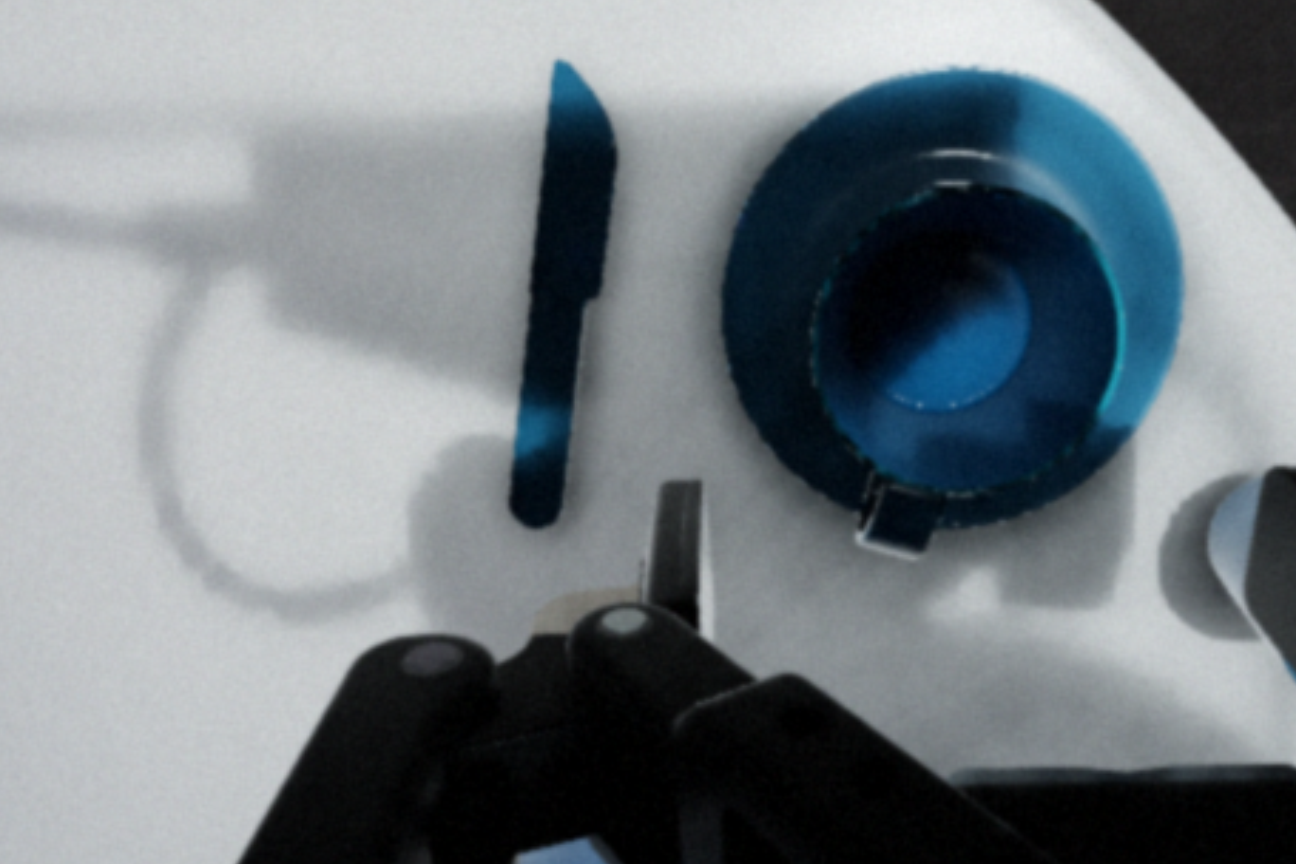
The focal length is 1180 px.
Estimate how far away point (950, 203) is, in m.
0.226
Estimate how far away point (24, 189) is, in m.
0.266
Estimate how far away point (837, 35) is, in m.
0.248
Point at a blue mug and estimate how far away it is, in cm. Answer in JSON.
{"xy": [1007, 288], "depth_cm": 25.4}
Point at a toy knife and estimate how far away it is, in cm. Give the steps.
Position in the image: (569, 231)
Endpoints: (539, 528), (588, 85)
Size in the image = sqrt((588 - 539)^2 + (528 - 85)^2) = 446 px
Actual size ≈ 9.9 cm
Depth = focal length * actual size / size in the image = 1180 * 9.9 / 446 = 26.2 cm
